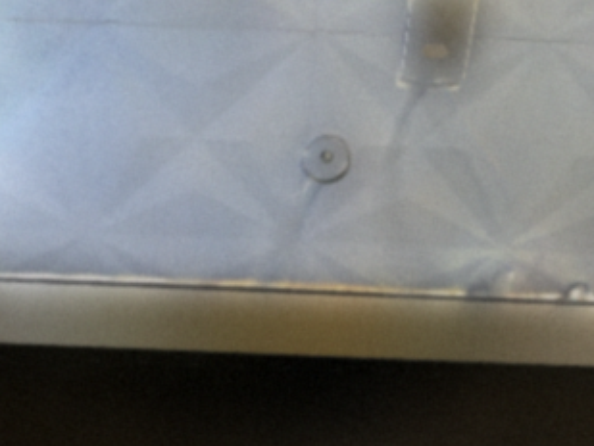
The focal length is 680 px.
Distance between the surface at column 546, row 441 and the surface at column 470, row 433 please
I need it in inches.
Somewhere around 4.6 in.
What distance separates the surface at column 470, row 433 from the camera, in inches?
About 42.8 in.
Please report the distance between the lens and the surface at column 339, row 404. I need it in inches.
The camera is 40.9 in from the surface at column 339, row 404.
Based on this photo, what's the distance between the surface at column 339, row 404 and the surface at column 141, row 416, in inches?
11.5 in
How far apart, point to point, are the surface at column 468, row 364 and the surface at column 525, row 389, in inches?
Close to 3.9 in.
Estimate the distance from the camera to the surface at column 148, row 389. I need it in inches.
39.0 in or so.
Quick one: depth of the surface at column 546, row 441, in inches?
The depth is 43.7 in.
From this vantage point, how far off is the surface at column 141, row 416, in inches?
Looks like 39.6 in.
